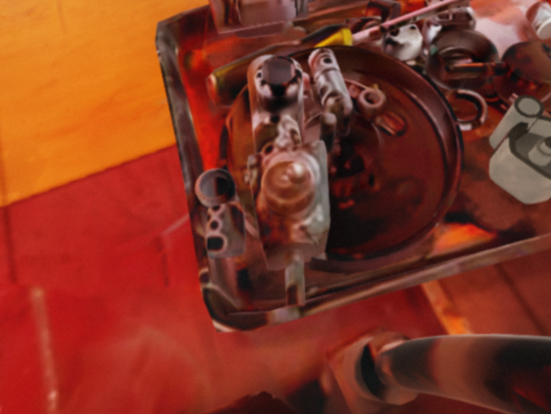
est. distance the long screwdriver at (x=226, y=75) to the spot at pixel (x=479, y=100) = 18 centimeters
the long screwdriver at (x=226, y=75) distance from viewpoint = 28 centimeters
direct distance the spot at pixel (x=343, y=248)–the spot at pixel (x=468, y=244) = 8 centimeters
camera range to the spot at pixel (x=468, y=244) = 25 centimeters
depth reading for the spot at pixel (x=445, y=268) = 22 centimeters
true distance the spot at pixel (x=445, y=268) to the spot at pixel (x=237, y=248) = 11 centimeters
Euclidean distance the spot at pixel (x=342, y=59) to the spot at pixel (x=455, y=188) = 13 centimeters
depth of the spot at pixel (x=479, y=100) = 28 centimeters
